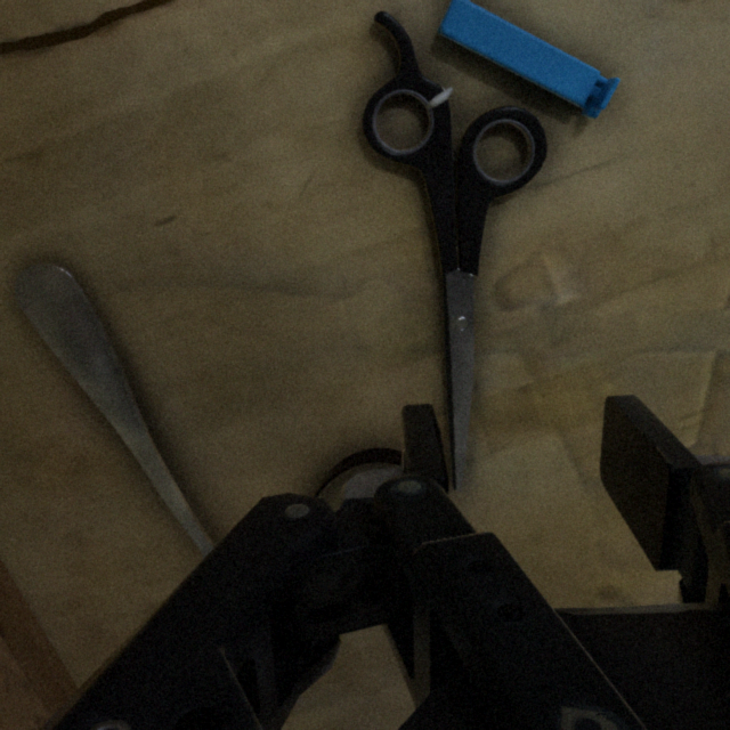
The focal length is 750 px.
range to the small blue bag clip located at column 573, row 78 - 9.5 in
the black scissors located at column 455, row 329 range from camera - 10.6 in
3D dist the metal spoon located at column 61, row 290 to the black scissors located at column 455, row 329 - 5.6 in
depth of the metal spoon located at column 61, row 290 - 10.5 in
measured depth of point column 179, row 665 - 3.4 in
